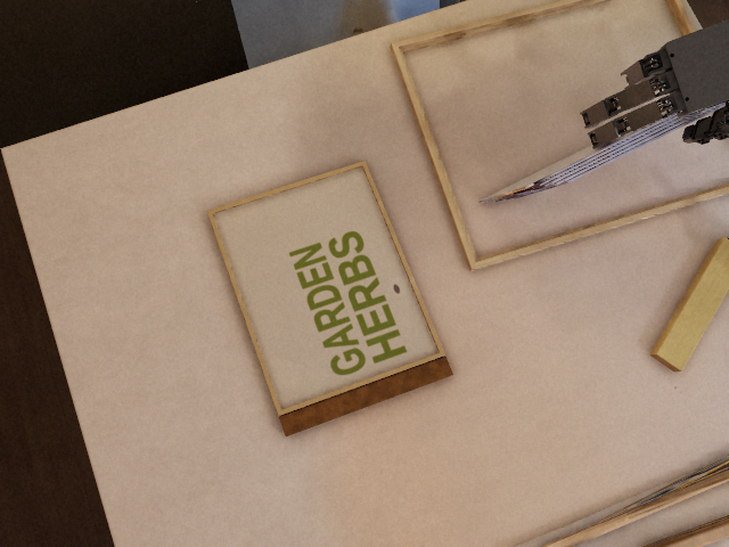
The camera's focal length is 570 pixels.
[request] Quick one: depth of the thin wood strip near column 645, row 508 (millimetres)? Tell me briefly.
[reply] 817 millimetres from the camera.
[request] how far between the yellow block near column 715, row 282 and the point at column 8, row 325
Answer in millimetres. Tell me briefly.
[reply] 1863 millimetres
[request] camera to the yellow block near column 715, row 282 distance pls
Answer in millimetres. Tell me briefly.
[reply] Its depth is about 893 millimetres.
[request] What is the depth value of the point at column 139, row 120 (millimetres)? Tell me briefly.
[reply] Somewhere near 929 millimetres.
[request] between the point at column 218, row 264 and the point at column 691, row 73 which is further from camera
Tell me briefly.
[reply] The point at column 218, row 264 is deeper.
